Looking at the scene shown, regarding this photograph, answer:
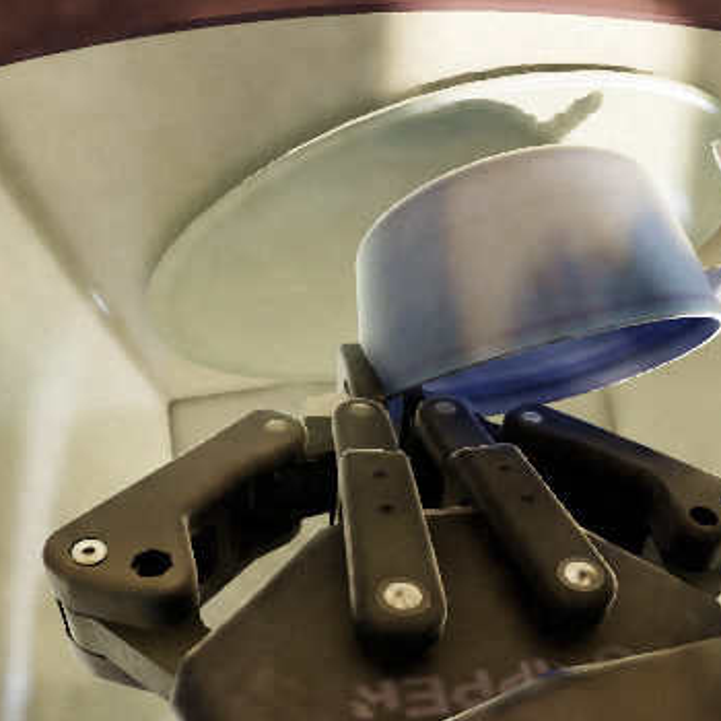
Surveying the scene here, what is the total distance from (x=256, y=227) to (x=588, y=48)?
13.0cm

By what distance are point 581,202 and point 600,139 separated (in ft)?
0.304

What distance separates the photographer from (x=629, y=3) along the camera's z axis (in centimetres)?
14.3

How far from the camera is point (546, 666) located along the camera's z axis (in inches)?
2.71

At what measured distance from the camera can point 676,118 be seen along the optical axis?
0.190 metres

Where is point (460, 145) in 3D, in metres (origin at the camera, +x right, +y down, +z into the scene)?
(0.034, -0.069, 0.185)

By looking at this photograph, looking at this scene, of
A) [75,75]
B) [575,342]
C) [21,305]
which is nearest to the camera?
[75,75]

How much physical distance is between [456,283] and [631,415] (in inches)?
15.48

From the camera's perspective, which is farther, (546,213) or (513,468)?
(546,213)

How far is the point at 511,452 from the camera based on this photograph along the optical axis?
0.345 ft

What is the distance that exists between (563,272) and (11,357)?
5.68 inches

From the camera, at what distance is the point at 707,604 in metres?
0.078

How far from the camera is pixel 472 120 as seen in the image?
0.173 m

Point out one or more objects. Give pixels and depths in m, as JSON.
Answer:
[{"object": "blue container", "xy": [495, 307], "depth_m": 0.122}]

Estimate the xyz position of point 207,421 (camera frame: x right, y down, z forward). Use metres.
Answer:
(-0.115, 0.047, 0.440)

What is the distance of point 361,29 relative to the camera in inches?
5.31

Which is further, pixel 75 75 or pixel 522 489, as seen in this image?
pixel 75 75

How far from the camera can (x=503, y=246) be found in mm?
125
